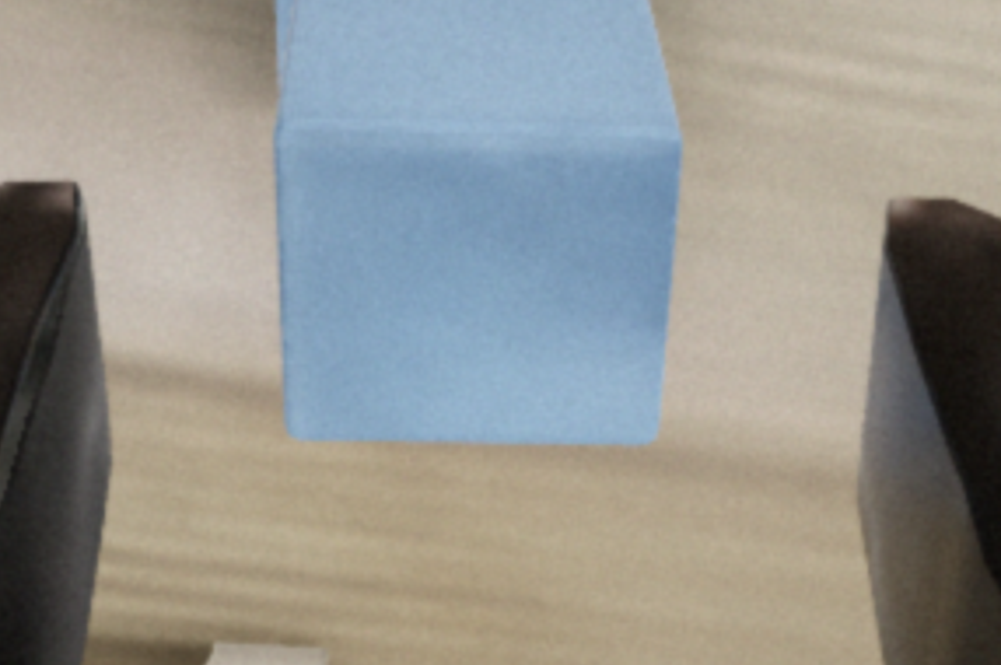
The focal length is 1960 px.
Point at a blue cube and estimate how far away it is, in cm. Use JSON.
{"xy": [491, 292], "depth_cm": 14.6}
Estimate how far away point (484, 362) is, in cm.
14.9
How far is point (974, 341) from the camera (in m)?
0.11
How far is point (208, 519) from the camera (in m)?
0.23
